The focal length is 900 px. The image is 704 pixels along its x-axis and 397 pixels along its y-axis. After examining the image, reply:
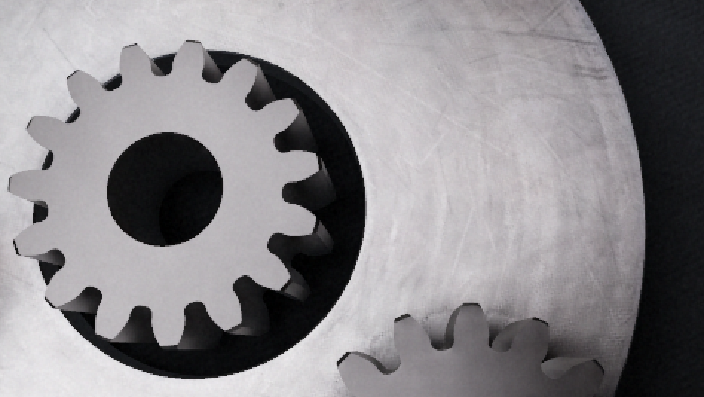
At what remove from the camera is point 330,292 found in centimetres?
14.6

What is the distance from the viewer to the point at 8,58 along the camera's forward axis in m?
0.15

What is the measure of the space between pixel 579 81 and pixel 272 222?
55mm

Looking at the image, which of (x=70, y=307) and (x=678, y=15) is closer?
(x=70, y=307)

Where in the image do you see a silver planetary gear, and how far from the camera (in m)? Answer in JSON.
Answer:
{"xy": [507, 387], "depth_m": 0.109}

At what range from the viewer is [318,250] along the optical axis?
0.14 m

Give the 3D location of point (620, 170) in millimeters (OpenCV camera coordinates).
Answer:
(42, -4, 138)

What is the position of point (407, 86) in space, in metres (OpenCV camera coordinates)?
(0.009, -0.018, 0.142)

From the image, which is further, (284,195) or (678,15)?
(678,15)

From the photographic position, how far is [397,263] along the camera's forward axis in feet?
0.45

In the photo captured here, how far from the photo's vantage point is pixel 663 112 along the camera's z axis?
147mm

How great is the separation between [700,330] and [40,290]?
0.336 feet

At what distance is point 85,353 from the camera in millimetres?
138

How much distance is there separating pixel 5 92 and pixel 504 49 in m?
0.08

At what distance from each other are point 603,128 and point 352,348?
0.05 m

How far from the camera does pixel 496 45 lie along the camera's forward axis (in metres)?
0.14

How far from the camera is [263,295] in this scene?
0.15m
